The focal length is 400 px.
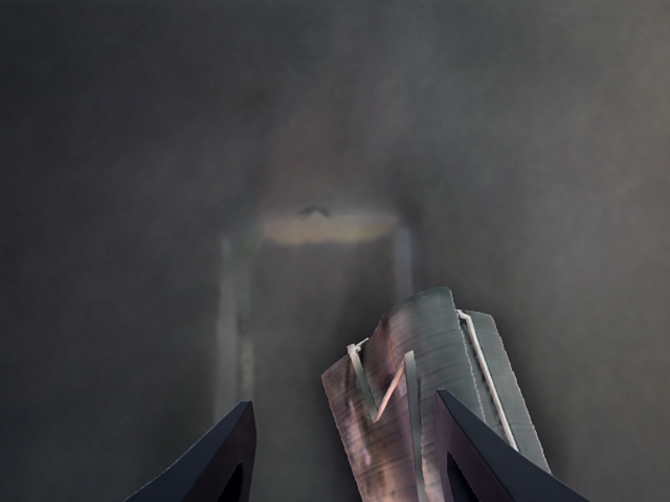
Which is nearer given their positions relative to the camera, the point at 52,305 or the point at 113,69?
the point at 52,305

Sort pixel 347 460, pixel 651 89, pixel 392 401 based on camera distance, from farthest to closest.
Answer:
pixel 651 89, pixel 347 460, pixel 392 401

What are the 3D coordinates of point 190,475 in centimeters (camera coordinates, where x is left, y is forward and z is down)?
(2.6, 7.2, 4.0)

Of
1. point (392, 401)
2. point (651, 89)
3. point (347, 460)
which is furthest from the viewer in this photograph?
point (651, 89)

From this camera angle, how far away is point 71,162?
200 mm

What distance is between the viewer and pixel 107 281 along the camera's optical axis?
18.6 cm

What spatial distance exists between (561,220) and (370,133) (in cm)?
9.8

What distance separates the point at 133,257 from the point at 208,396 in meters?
0.073

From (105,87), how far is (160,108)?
0.108 ft

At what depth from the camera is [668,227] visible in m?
0.183

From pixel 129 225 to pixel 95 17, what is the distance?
122mm

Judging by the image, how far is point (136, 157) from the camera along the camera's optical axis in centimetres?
19.9

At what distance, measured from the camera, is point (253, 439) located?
10.8 cm

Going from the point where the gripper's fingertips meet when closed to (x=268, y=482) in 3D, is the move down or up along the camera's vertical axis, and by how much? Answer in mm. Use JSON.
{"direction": "down", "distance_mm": 52}

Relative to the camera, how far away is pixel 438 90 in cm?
20.2

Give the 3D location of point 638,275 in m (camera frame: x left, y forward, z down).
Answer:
(-0.134, 0.179, 0.011)

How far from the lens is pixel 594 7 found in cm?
20.9

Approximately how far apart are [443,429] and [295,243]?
0.364 feet

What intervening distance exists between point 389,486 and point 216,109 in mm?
184

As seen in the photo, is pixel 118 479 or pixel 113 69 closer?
pixel 118 479

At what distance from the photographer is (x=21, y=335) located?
18.2 cm

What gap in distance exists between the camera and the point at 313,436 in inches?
6.65

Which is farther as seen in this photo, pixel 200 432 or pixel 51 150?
pixel 51 150

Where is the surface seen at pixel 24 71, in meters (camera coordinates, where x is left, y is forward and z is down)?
(0.163, 0.212, -0.095)

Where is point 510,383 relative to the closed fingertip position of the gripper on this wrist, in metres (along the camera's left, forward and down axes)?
(-0.063, 0.042, 0.006)

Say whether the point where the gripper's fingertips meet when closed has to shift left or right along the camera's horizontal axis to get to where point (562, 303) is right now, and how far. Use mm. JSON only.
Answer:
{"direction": "right", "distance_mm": 98}

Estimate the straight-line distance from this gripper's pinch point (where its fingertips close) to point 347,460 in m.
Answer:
0.072
